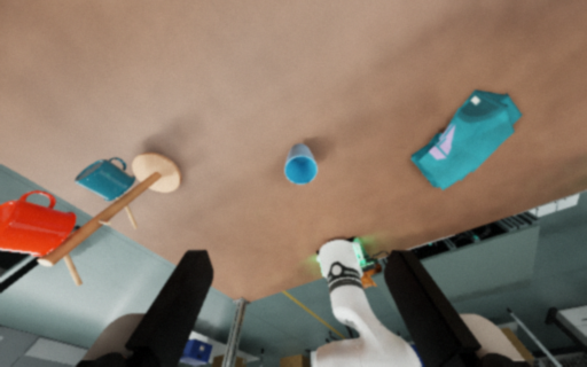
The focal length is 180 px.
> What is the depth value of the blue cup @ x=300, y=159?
Estimated at 517 millimeters.
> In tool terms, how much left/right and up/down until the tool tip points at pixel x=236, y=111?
147 millimeters to the left and 21 millimeters up, then it's aligned.
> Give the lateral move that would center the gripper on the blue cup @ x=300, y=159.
Should be 19 millimeters to the right.
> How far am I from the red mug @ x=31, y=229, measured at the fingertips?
The gap is 433 millimeters.
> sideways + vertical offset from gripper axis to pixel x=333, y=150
In the gripper's own frame, pointing the fingers straight at pixel x=333, y=150 calls for a shift of 111 millimeters to the right and 84 millimeters down.
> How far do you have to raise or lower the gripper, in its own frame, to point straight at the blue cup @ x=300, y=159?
For the arm to point straight at the blue cup @ x=300, y=159, its up/down shift in the gripper frame is 111 millimeters down.
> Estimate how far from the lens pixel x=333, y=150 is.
Maybe 507 millimeters.
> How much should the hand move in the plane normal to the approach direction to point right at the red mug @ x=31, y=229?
To center the red mug @ x=31, y=229 on the tool axis, the gripper moves 397 millimeters to the left and 113 millimeters down.
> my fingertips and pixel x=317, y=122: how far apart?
Around 415 millimeters, I'd say.
